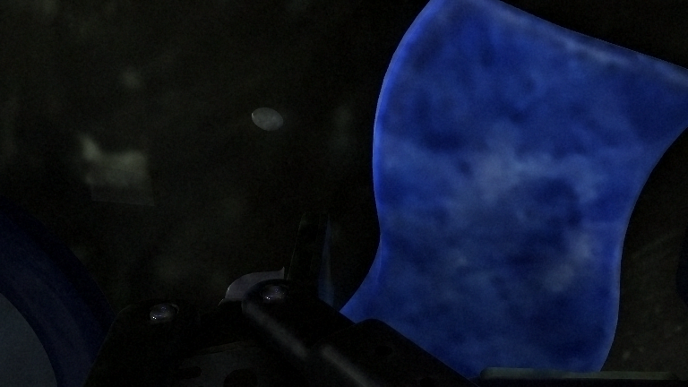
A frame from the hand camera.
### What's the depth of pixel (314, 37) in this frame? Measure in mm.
Approx. 164 millimetres

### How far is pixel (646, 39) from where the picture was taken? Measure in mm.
Approx. 160 millimetres

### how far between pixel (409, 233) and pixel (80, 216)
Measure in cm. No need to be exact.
Approx. 10 centimetres

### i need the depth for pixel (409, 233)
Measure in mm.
Approx. 161 millimetres

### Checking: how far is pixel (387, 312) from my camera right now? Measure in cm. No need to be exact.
Approx. 17 centimetres

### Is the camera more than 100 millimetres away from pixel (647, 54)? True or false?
True

